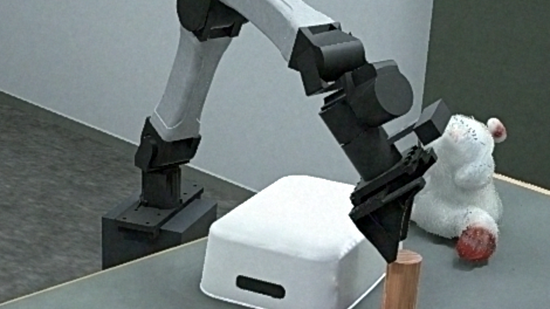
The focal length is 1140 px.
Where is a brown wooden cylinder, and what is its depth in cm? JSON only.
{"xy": [398, 283], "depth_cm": 145.7}
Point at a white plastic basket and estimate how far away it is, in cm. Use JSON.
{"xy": [322, 266], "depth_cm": 147.1}
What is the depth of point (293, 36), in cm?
141.4
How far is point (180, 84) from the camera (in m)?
1.67
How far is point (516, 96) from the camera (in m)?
2.91
